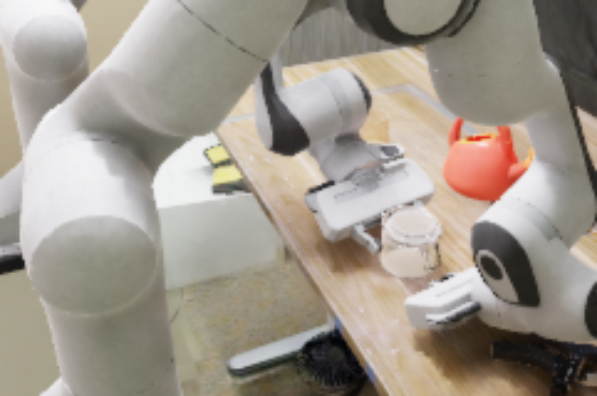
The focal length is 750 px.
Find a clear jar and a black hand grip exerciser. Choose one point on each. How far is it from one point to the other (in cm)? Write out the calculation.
Clear jar: at (417, 228), depth ≈ 106.9 cm
Black hand grip exerciser: at (588, 352), depth ≈ 93.3 cm
Offset across the image ≈ 23.6 cm
Depth offset = 106.9 − 93.3 = 13.6 cm
Distance = √(offset across the image² + depth offset²) = √(23.6² + 13.6²) = 27.2 cm
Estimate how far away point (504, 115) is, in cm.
71.4
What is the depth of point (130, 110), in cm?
62.4
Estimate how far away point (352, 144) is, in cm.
117.4
